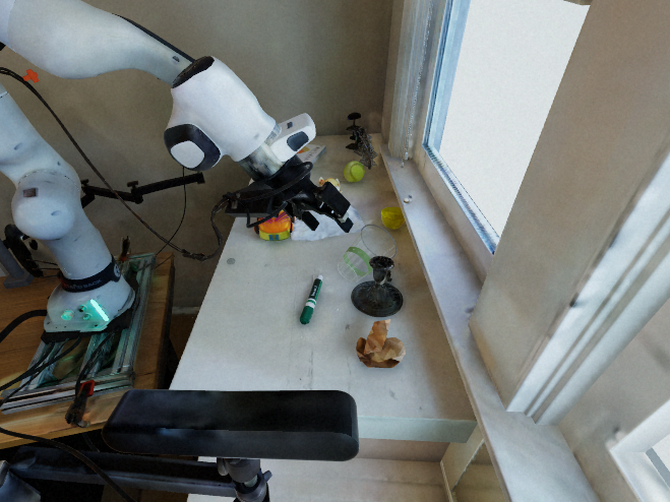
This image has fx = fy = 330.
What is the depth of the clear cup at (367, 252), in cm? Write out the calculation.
Physical size ≈ 12.9 cm
Endpoints: (343, 277), (388, 232)
Size in the image = sqrt((388 - 343)^2 + (277 - 232)^2) = 64 px
Depth = focal length * physical size / size in the image = 330 * 12.9 / 64 = 66.5 cm
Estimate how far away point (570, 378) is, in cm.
32.2
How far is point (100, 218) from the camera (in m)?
1.72
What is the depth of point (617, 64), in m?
0.24
